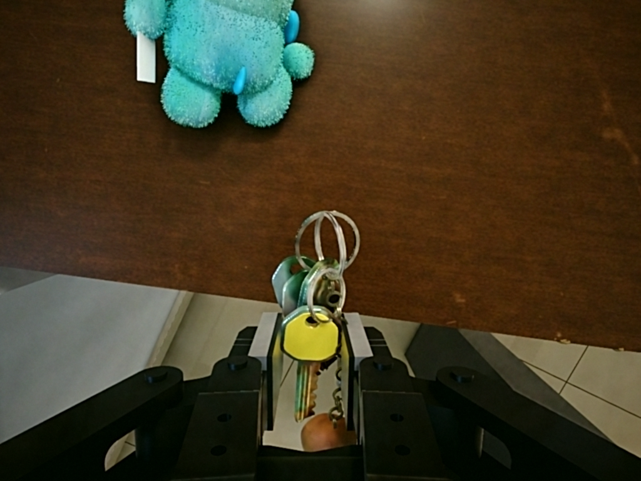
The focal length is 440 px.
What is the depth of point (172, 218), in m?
0.251
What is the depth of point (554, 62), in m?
0.240
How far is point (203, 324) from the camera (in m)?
1.024
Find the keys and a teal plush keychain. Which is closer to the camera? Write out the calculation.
Keys: pixel (319, 296), depth ~ 14.3 cm
Teal plush keychain: pixel (251, 42), depth ~ 20.1 cm
Depths: 14.3 < 20.1
Closer to the camera: keys
